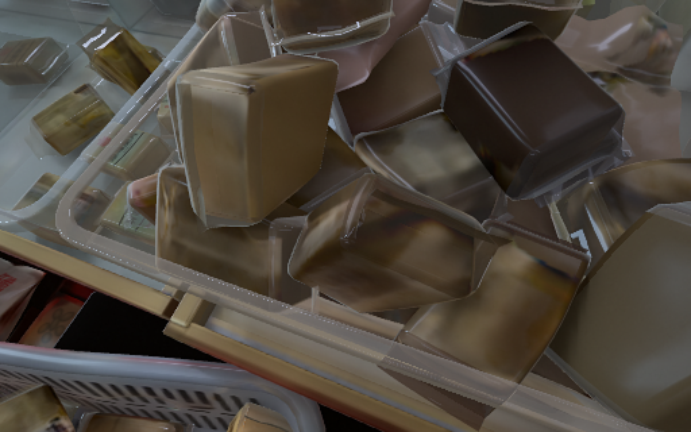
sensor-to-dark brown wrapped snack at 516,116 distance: 15.3 centimeters
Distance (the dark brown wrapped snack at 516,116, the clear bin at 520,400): 10.2 centimeters
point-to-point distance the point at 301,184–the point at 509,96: 9.3 centimeters
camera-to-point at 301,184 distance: 17.0 centimeters
